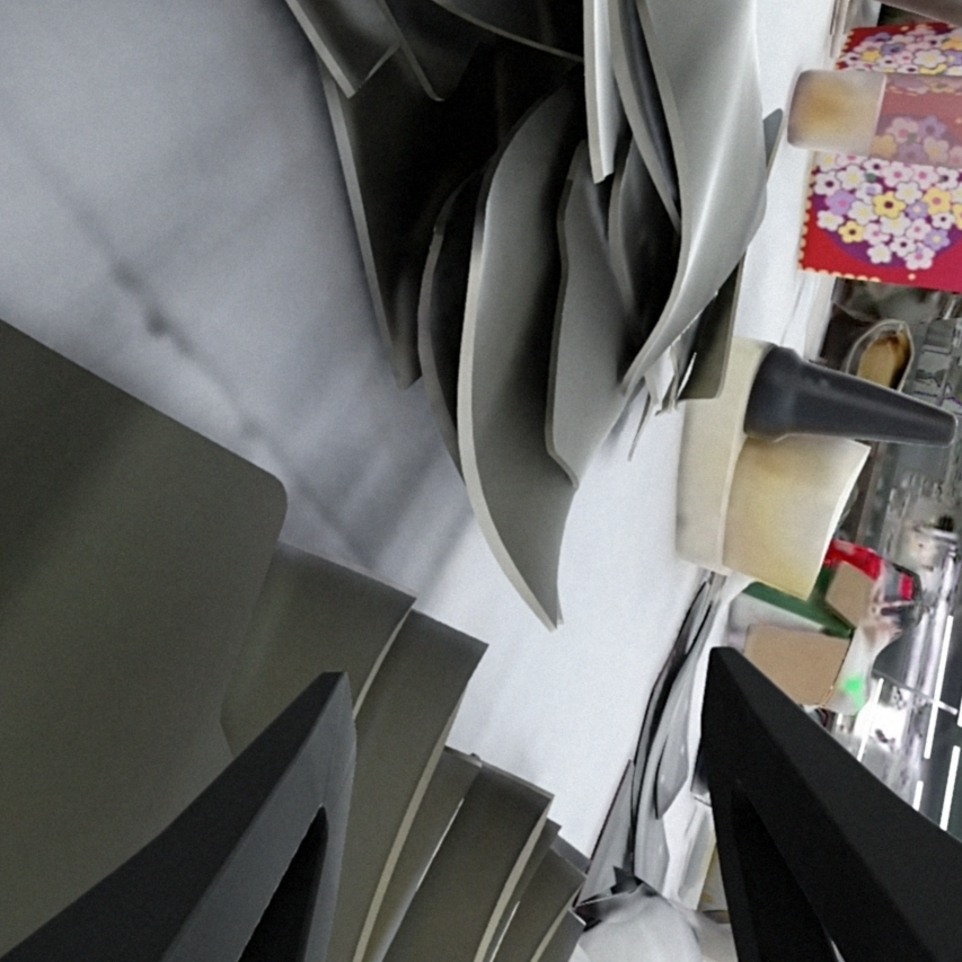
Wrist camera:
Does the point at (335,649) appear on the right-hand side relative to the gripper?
No
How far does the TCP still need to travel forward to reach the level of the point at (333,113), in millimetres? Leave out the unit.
100
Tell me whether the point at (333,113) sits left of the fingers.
Yes
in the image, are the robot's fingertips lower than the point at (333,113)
Yes
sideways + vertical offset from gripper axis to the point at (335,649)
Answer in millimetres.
left by 43, then down by 52
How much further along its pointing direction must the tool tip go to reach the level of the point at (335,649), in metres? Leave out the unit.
0.063
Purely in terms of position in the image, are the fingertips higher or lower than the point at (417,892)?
Higher
